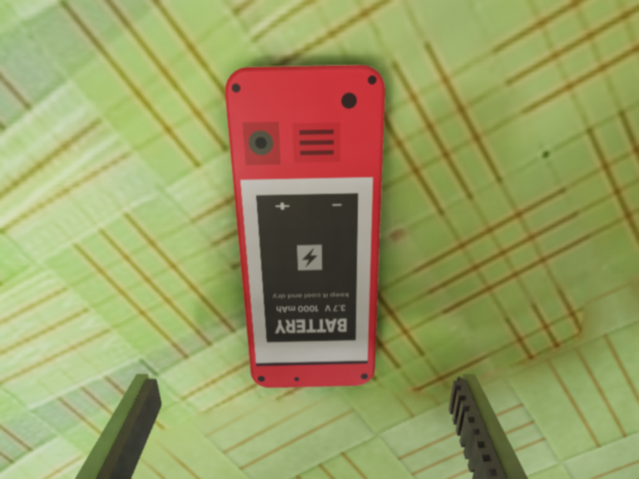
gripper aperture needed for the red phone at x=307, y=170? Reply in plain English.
Approximately 4.5cm.

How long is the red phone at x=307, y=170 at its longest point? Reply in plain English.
I'd say 11.0cm.

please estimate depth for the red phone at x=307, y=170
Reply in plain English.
Roughly 13.4cm from the viewpoint.

